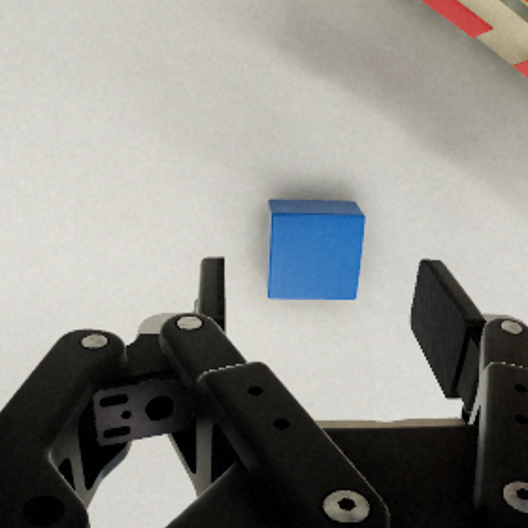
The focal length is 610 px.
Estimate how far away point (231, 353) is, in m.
0.11
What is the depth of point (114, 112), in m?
0.18
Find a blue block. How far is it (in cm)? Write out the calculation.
Pixel: (300, 232)
Edges: (313, 299), (316, 200)
Size in the image = √((316 − 313)² + (299 − 200)²) = 99 px
Real size ≈ 3.1 cm
Distance = focal length × real size ÷ size in the image = 610 × 3.1 ÷ 99 = 19.1 cm
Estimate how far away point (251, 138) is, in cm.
18.6
